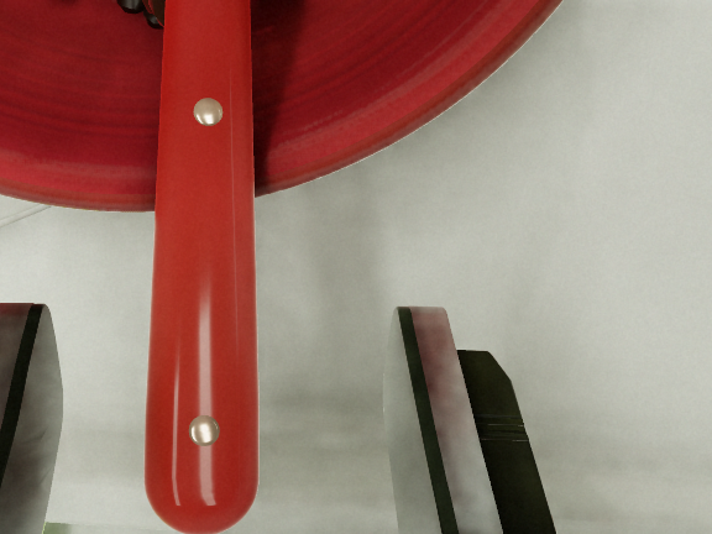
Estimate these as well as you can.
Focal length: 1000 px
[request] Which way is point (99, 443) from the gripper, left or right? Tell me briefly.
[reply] I'm going with left.
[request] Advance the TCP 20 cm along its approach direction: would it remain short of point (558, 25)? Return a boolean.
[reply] false
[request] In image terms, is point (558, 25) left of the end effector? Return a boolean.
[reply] false
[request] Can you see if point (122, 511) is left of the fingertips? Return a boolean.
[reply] true
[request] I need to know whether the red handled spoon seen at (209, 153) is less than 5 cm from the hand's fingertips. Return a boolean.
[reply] true
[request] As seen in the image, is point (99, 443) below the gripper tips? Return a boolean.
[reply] True.
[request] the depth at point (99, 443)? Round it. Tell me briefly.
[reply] Roughly 24 cm from the viewpoint.
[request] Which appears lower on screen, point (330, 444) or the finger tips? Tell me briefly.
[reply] Point (330, 444) is lower in the image.
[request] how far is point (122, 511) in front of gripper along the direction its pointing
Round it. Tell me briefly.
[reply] Still 4 cm.
